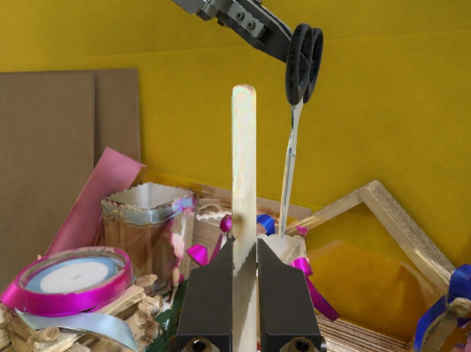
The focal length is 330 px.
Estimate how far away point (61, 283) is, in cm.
31.8
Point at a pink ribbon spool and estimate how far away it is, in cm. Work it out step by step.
Pixel: (72, 300)
Edges: (0, 295), (132, 268)
Apparent size = √((132 − 0)² + (295 − 268)²) = 135 px
True size ≈ 12.5 cm
Distance = focal length × true size ÷ apparent size = 330 × 12.5 ÷ 135 = 30.6 cm
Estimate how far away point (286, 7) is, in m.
0.34
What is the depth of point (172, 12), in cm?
42.4
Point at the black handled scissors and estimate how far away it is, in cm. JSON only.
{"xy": [296, 78], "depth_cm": 21.0}
